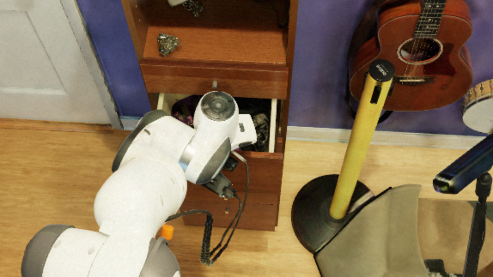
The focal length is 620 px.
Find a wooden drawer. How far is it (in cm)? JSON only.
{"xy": [161, 73], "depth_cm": 148.5}
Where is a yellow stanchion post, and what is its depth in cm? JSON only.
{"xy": [308, 215], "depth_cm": 239.1}
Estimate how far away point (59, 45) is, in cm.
213.1
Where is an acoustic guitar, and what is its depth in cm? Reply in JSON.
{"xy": [412, 39], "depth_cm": 171.7}
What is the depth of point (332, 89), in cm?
226.9
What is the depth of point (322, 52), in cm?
207.4
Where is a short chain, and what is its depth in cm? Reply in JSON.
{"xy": [197, 7], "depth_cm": 149.0}
